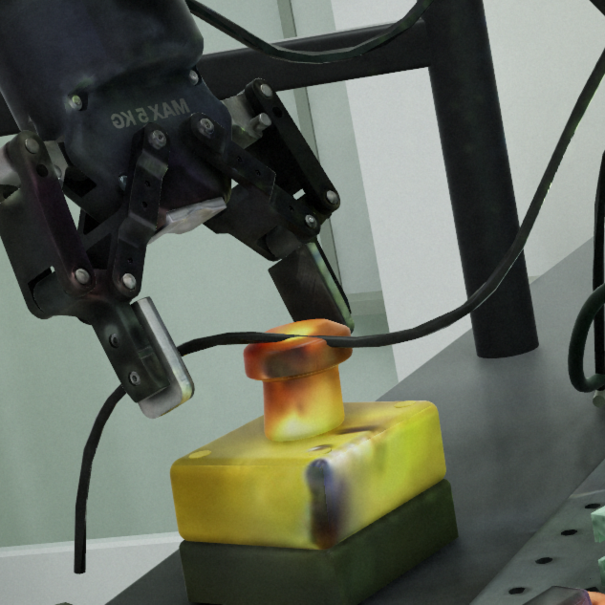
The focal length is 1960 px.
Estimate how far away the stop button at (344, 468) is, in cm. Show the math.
Actual size ≈ 9.9 cm
Opposite edges: (172, 489), (444, 456)
Size in pixels = √((444 - 172)² + (489 - 456)²) = 274 px
Depth = focal length · actual size / size in pixels = 1960 · 9.9 / 274 = 70.8 cm
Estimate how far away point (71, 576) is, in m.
2.512
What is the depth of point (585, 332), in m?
0.758
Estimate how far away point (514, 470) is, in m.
0.790
